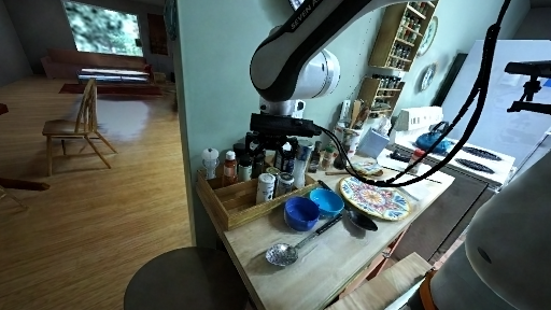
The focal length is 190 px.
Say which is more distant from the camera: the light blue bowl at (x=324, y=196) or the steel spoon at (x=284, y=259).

the light blue bowl

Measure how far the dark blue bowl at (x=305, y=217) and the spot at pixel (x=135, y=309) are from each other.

593 mm

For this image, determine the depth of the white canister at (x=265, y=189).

560 mm

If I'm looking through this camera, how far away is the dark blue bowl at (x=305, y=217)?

603 mm

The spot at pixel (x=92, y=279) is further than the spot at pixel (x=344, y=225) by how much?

570 mm

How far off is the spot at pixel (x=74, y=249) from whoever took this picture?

1318 mm

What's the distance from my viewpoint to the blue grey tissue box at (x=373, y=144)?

1064 mm

